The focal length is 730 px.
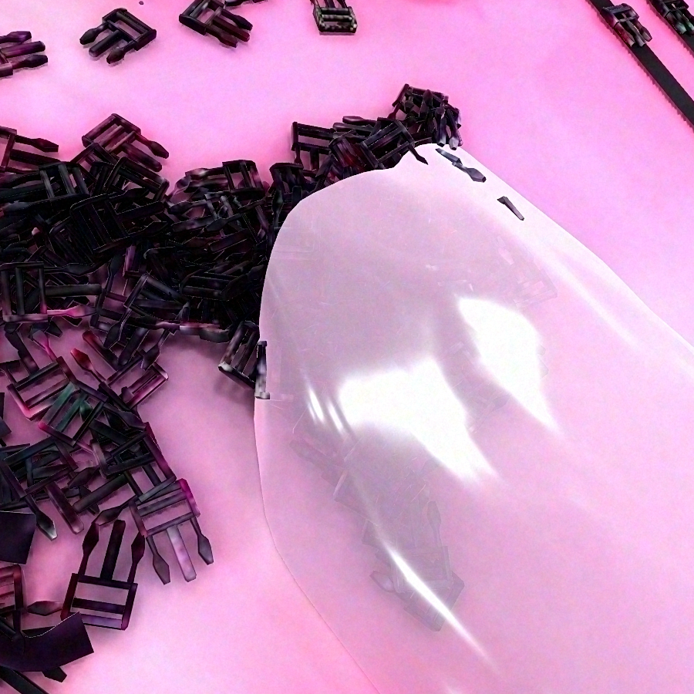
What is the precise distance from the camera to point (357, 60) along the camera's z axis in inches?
16.02

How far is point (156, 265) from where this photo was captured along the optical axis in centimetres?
29.2

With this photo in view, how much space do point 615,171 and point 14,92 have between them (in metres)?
0.320

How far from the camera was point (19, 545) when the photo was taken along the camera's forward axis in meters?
0.249

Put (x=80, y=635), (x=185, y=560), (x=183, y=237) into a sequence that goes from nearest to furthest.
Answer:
1. (x=80, y=635)
2. (x=185, y=560)
3. (x=183, y=237)

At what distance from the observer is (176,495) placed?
27.2cm

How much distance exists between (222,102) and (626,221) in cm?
22.8

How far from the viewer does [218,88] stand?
14.63 inches

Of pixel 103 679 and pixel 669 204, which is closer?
pixel 103 679

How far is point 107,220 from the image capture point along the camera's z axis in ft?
1.022

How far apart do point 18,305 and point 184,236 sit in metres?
0.076

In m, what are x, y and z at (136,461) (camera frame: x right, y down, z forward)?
(-0.078, 0.042, 0.271)

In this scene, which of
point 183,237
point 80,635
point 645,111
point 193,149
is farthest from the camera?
point 645,111

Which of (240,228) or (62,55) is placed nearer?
(240,228)

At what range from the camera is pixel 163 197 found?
318 mm

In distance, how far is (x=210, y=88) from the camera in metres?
0.370

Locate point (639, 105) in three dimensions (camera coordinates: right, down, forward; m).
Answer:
(0.182, -0.151, 0.455)

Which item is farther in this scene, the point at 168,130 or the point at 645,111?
the point at 645,111

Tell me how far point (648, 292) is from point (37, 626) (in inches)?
12.70

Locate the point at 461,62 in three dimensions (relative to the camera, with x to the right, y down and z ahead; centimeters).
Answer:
(6.7, -16.7, 42.9)

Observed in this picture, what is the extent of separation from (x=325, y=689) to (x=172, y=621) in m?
0.060

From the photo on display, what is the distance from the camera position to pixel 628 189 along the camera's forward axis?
419 mm

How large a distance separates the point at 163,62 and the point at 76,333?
0.516 ft
